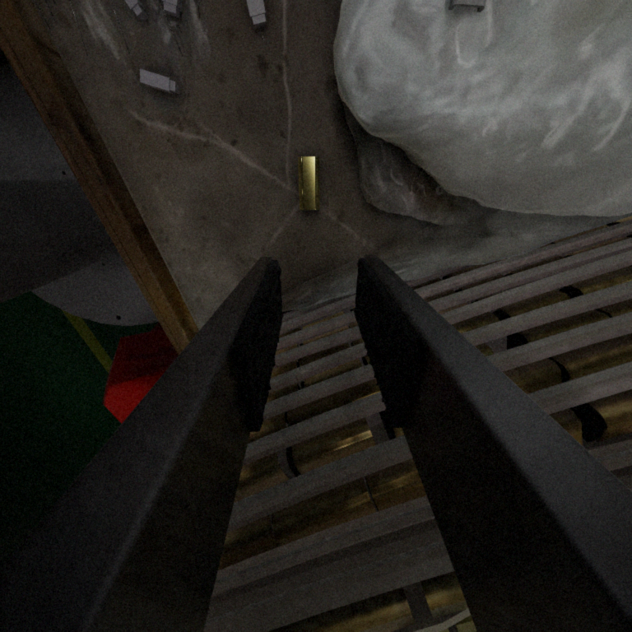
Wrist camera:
Operator: I want to know how far the loose white block located at (157, 80) is from the camera. Answer in a sentence.
Robot: The camera depth at the loose white block located at (157, 80) is 7.0 inches.
Operator: Based on this photo, what's the distance between the gold metal tube located at (308, 172) and the loose white block located at (157, 80)? Answer in a sentence.
Robot: The straight-line distance between the gold metal tube located at (308, 172) and the loose white block located at (157, 80) is 4.5 inches.
Operator: I'd like to know the distance between the point at (78, 459) and the point at (234, 543). Answer in a sentence.
Robot: The Euclidean distance from the point at (78, 459) to the point at (234, 543) measures 71.2 inches.
